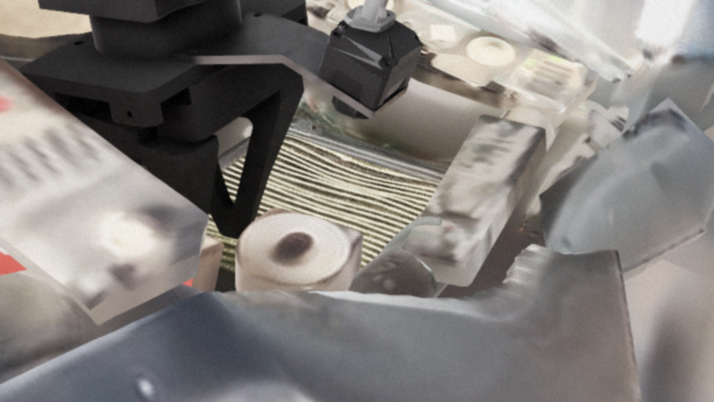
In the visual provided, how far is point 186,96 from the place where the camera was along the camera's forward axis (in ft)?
1.311

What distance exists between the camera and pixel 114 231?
0.786 feet

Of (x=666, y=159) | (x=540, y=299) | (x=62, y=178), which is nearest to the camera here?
(x=62, y=178)

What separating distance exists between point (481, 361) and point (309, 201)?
9.63 inches

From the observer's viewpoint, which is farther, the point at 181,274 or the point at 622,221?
the point at 622,221

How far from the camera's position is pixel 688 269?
2.415ft

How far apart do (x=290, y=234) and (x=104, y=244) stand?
109mm

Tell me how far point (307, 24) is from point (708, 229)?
40.5cm

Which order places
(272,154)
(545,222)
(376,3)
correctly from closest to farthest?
(376,3) → (272,154) → (545,222)

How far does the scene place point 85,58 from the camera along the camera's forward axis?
41.3cm

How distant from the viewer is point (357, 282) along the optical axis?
1.342ft

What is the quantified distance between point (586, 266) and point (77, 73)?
22.5cm

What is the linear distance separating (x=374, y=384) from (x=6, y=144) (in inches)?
3.92

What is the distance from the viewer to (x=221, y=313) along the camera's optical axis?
22.3 centimetres

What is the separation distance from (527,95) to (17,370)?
1.253ft

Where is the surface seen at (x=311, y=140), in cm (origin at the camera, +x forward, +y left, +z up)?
(59.1, 2.4, 3.2)

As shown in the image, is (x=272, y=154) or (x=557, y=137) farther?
(x=557, y=137)

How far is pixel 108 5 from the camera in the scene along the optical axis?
386 mm

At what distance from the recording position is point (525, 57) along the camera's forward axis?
1.884ft

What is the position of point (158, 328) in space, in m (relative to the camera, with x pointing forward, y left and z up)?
(0.210, 0.037, -0.024)

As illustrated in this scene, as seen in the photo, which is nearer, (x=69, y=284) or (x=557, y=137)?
(x=69, y=284)

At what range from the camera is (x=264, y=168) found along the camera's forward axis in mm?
463

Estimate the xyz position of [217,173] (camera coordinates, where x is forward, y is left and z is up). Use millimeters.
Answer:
(484, 61, 12)
